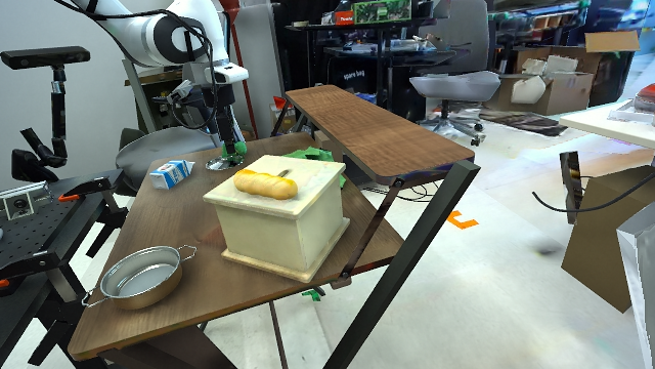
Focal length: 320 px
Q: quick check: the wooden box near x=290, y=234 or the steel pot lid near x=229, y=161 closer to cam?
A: The wooden box.
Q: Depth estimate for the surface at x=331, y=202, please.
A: 0.477 m.
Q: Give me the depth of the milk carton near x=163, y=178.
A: 0.706 m.
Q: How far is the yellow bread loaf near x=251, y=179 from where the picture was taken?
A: 0.418 m.
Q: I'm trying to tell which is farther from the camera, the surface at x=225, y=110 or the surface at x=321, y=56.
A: The surface at x=321, y=56.
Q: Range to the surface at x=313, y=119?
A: 0.658 m.
